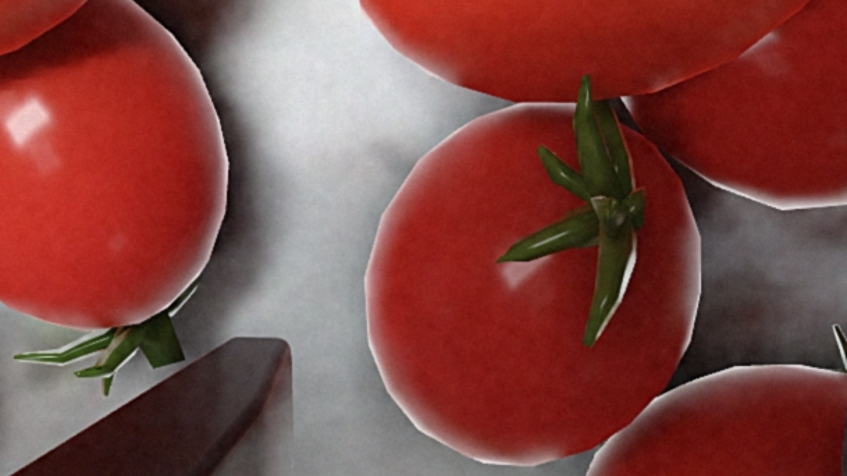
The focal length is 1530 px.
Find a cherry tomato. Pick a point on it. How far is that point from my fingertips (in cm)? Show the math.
Where the fingertips would meet: at (567, 415), depth ≈ 10.9 cm
Cherry tomato: at (558, 255), depth ≈ 11.1 cm
Forward = object depth - fingertip depth = 11.1 - 10.9 = 0.2 cm
Right of the fingertips ≈ 0.0 cm
Down from the fingertips ≈ -1.1 cm
Straight-line distance = √(forward² + right² + down²) = √(0.2² + 0.0² + (-1.1)²) = 1.1 cm
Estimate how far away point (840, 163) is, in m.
0.113
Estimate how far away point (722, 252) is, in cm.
13.7
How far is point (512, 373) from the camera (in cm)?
11.2
